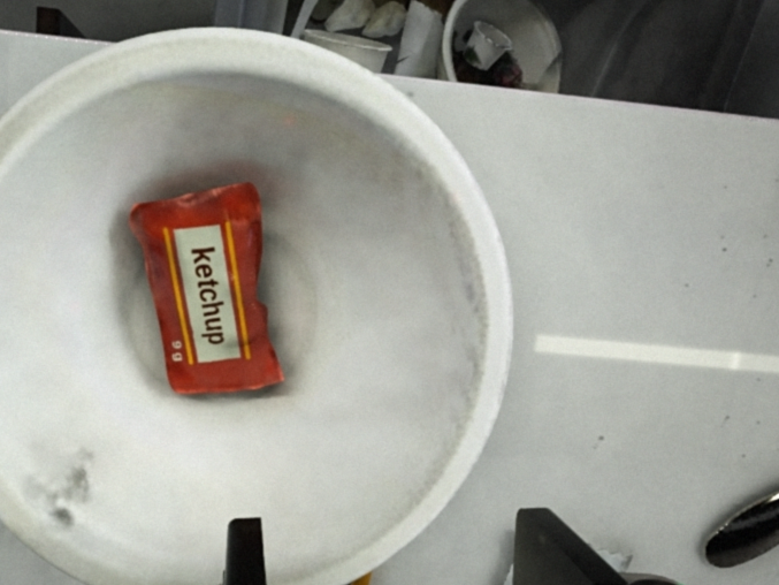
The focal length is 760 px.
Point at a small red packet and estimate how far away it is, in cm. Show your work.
Location: (235, 354)
Opposite edges: (191, 193), (228, 391)
Size in pixels = √((228 - 191)² + (391 - 193)²) = 201 px
True size ≈ 6.7 cm
Distance = focal length × true size / size in pixels = 760 × 6.7 / 201 = 25.3 cm
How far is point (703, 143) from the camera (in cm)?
26.1
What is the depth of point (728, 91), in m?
0.576
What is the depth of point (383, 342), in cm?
24.1
